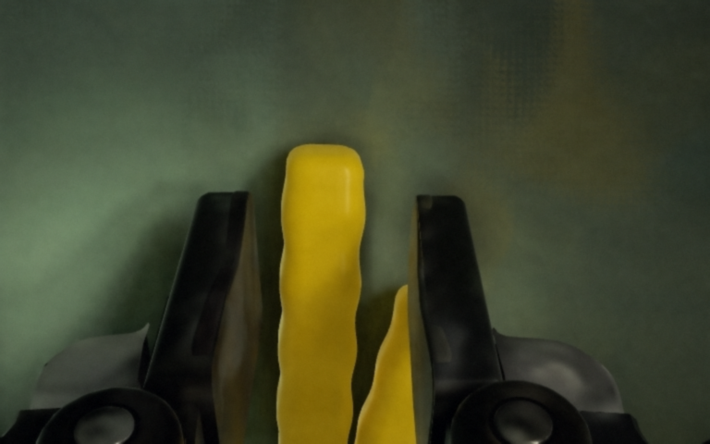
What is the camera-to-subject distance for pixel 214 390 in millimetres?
77

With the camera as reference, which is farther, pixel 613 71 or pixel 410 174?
pixel 410 174

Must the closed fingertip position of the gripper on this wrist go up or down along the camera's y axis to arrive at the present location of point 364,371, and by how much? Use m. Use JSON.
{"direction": "down", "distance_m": 0.023}

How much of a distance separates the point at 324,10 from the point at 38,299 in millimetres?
63

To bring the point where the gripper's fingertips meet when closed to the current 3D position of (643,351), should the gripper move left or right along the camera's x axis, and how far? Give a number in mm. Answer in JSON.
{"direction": "right", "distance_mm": 47}

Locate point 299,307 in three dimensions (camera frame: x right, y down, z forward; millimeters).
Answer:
(-8, 12, 115)

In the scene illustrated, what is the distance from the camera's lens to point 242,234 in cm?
9.6

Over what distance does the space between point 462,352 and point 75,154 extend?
0.205 ft

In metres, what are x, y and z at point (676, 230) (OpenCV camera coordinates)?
(0.042, 0.001, 0.104)

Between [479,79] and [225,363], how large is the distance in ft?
0.158

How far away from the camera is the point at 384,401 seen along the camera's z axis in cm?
12.3

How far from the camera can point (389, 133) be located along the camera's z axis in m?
0.116

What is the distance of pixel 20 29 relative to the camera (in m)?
0.086

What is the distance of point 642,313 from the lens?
4.56 inches

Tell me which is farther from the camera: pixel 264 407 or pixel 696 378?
pixel 264 407

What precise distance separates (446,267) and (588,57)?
0.029 meters

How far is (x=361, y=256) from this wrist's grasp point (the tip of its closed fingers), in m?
0.021

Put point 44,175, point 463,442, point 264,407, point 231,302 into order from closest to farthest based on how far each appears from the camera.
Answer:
point 463,442, point 231,302, point 44,175, point 264,407

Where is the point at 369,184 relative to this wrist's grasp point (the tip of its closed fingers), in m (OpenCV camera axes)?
(0.006, -0.009, 0.013)

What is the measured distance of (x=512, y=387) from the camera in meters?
0.071

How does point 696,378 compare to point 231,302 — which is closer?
point 231,302

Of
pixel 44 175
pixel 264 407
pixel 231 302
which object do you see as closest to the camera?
pixel 231 302

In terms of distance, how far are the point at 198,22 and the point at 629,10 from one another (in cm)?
4.9

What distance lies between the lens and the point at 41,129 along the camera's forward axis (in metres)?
0.103

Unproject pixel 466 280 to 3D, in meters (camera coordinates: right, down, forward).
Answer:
(0.012, 0.007, 0.089)

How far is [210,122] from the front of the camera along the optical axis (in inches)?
4.46

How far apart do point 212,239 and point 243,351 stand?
0.047 ft
